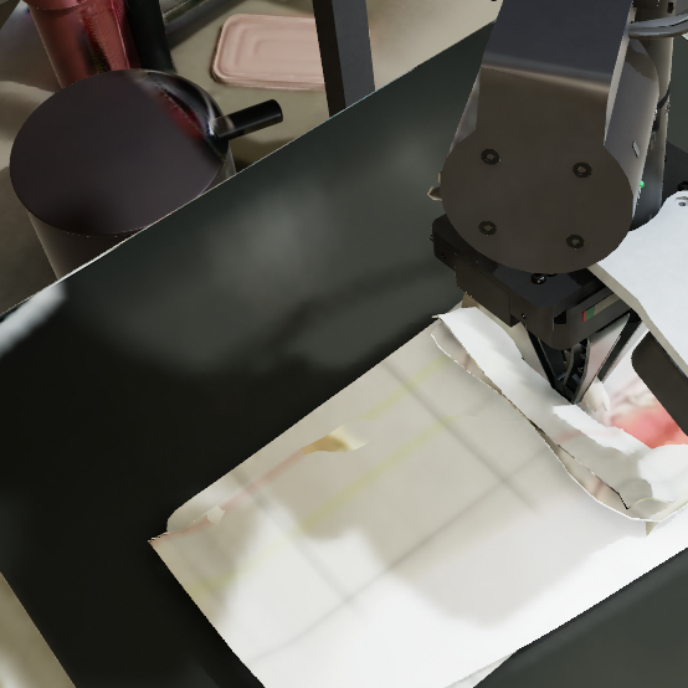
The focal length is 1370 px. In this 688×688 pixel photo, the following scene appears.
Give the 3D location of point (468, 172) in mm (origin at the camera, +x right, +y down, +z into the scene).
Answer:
(36, -49, 393)

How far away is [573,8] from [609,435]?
0.755 feet

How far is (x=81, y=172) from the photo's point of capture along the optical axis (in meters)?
1.596

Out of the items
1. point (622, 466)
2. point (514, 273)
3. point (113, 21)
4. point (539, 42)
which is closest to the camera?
point (539, 42)

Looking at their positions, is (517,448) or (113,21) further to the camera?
(113,21)

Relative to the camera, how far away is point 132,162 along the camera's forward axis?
1594 millimetres

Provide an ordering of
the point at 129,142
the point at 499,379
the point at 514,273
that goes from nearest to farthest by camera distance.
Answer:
1. the point at 514,273
2. the point at 499,379
3. the point at 129,142

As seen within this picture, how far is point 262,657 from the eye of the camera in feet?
1.767

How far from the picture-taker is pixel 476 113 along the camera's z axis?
15.37 inches

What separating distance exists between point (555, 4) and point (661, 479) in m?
0.234

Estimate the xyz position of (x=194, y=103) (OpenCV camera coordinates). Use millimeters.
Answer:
(-179, -288, 1653)

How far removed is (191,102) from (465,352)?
111.0cm

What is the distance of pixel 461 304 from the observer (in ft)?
2.075

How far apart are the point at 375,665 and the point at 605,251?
8.56 inches

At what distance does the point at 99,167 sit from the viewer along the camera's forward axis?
159.4cm

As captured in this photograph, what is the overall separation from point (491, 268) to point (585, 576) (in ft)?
0.460

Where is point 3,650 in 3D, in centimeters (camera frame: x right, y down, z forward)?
(-14.3, 12.9, 58.1)

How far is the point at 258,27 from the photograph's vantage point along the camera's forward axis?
1.985 metres

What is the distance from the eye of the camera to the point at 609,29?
1.234 ft

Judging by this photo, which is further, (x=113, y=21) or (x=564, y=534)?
(x=113, y=21)

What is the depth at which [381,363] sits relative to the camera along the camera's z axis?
62.1 centimetres

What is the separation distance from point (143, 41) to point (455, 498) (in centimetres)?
144.0

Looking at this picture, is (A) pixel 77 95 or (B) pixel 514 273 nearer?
(B) pixel 514 273
